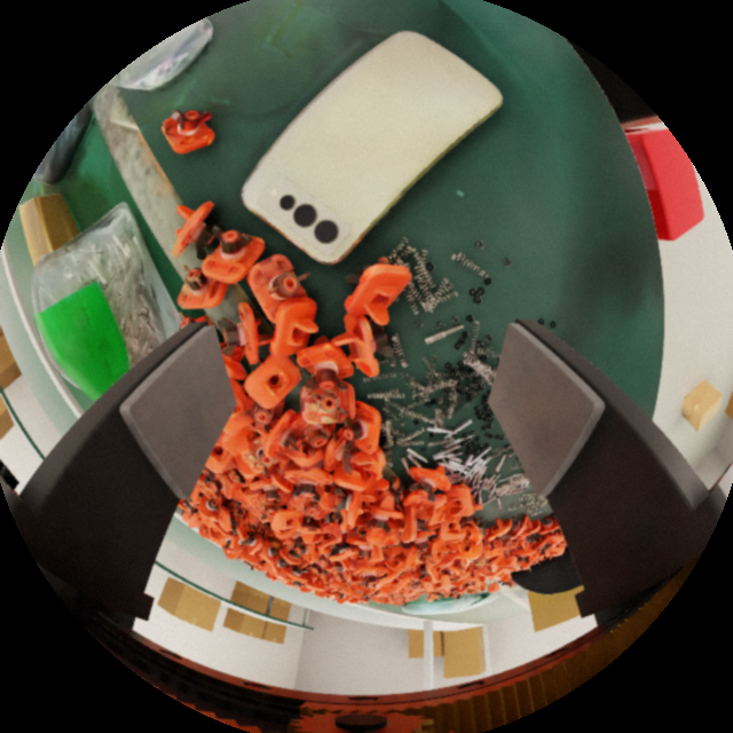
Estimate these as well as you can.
### Tell me the distance from the camera to the cream phone @ (387, 95).
83 millimetres

### Tell me the distance from the camera to the surface at (164, 333).
169 millimetres

### Tell me the distance from the camera to the surface at (442, 234).
129 millimetres

### Tell me the distance from the camera to the surface at (254, 121).
98 millimetres

